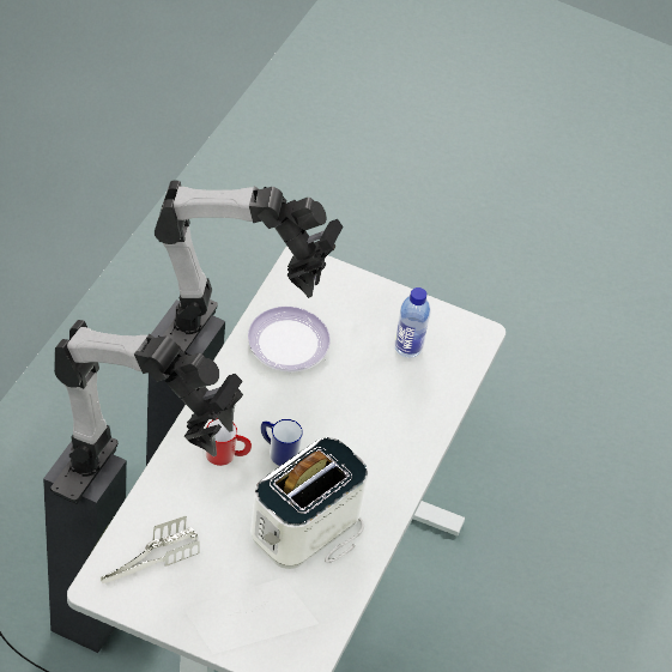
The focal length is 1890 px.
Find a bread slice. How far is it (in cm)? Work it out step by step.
Location: (316, 466)
Endpoints: (285, 484), (325, 455)
Span in pixels = sqrt((325 - 285)^2 + (484 - 455)^2) = 49 px
Real span: about 10.9 cm
Depth = focal length * real span / span in pixels = 1890 * 10.9 / 49 = 420.4 cm
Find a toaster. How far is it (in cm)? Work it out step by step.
Location: (294, 514)
Endpoints: (304, 562), (313, 442)
Span in pixels = sqrt((313 - 304)^2 + (562 - 442)^2) = 120 px
Real span: about 26.9 cm
Depth = focal length * real span / span in pixels = 1890 * 26.9 / 120 = 423.7 cm
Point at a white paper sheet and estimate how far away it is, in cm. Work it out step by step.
Location: (248, 609)
Endpoints: (197, 631), (301, 600)
Span in pixels = sqrt((301 - 197)^2 + (631 - 600)^2) = 109 px
Real span: about 24.0 cm
Depth = focal length * real span / span in pixels = 1890 * 24.0 / 109 = 416.1 cm
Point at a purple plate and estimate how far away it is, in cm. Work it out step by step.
Location: (300, 343)
Endpoints: (248, 339), (330, 339)
Span in pixels = 330 - 248 = 82 px
Real span: about 19.9 cm
Depth = focal length * real span / span in pixels = 1890 * 19.9 / 82 = 458.7 cm
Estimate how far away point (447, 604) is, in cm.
517.1
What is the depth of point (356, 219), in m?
5.993
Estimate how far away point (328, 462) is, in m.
4.199
